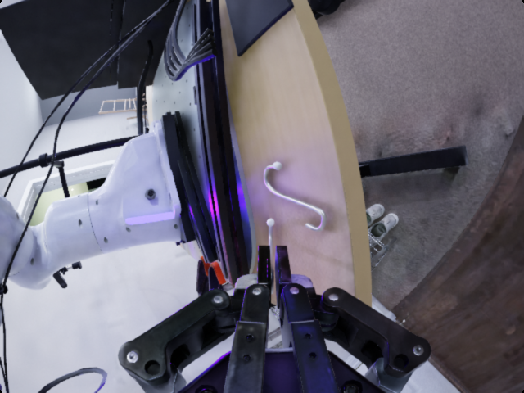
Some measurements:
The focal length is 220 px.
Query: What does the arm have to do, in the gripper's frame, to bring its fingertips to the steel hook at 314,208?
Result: It's 30 mm to the right, 29 mm up and 17 mm forward.
